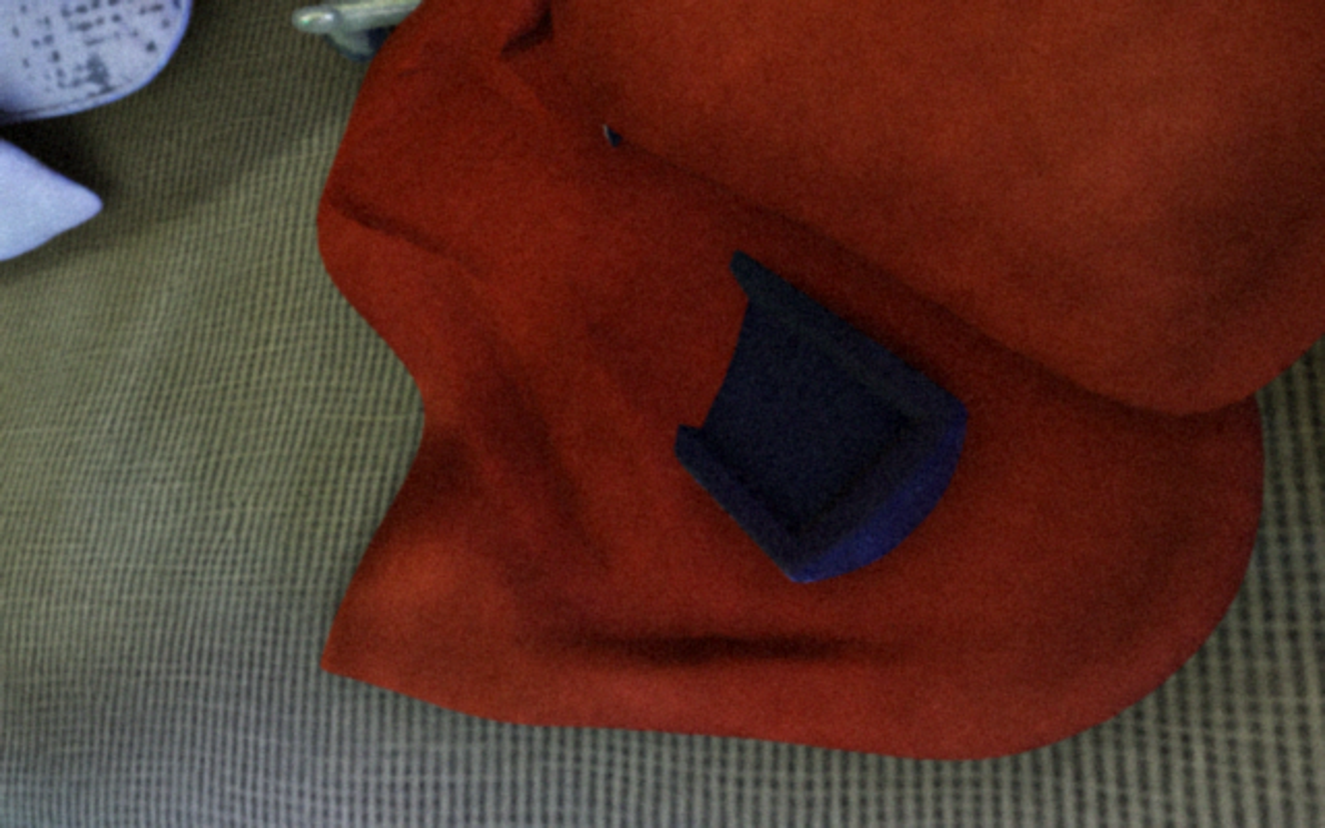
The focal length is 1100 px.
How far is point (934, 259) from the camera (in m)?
0.255
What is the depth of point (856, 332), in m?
0.280
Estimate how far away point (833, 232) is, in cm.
27.3
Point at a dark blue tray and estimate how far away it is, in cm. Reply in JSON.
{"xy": [808, 415], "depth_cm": 27.7}
